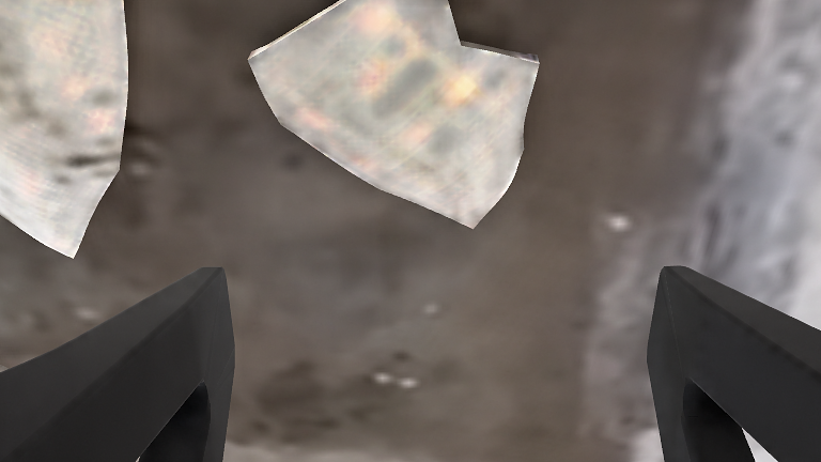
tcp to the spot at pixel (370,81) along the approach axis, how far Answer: about 22 mm
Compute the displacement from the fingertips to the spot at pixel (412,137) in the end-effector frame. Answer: left 4 mm; up 11 mm; forward 24 mm
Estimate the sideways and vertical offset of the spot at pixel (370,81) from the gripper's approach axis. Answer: left 9 mm; up 21 mm
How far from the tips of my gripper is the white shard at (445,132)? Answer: about 27 mm
